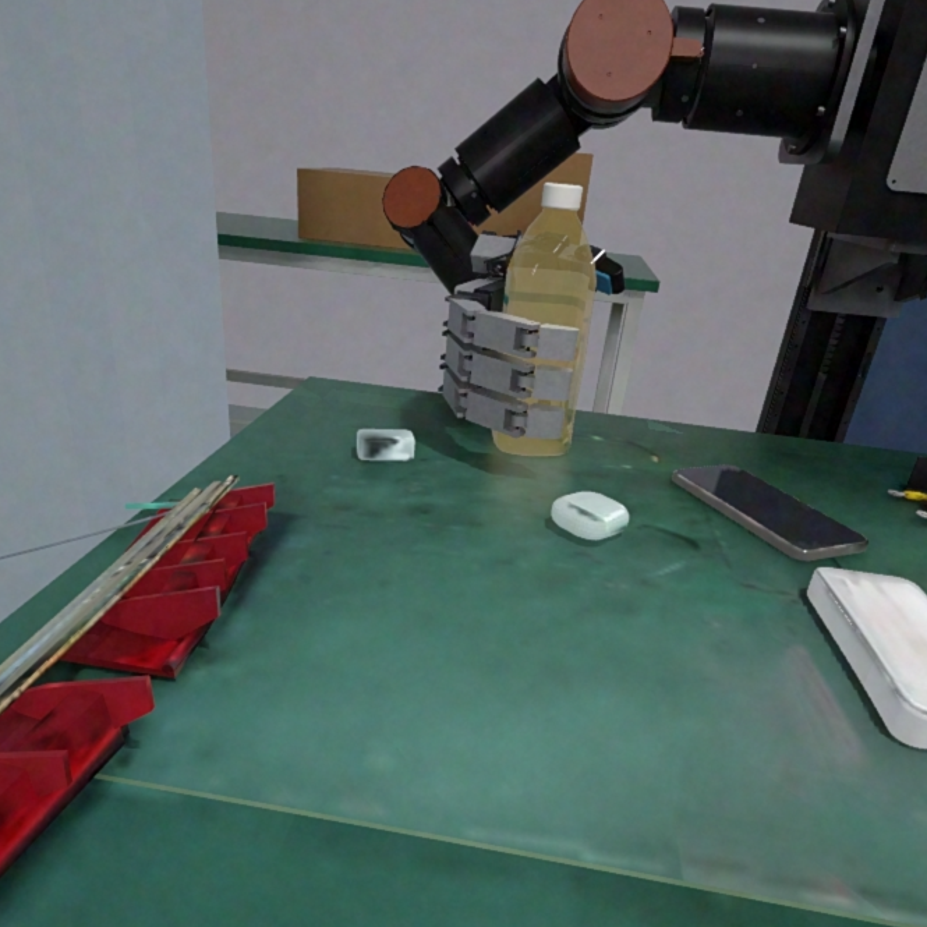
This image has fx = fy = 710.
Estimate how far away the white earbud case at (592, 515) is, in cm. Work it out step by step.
Physical size ≈ 5.7 cm
Opposite edges: (552, 515), (628, 515)
Size in pixels = 628 - 552 = 76 px
Distance from the camera = focal length * physical size / size in pixels = 710 * 5.7 / 76 = 53.2 cm
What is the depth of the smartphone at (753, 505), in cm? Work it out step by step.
Physical size ≈ 15.7 cm
Opposite edges: (685, 468), (842, 554)
Size in pixels = sqrt((842 - 685)^2 + (554 - 468)^2) = 179 px
Distance from the camera = focal length * physical size / size in pixels = 710 * 15.7 / 179 = 62.3 cm
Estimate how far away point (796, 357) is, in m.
1.195
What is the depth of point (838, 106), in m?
0.820
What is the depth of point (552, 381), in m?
0.575
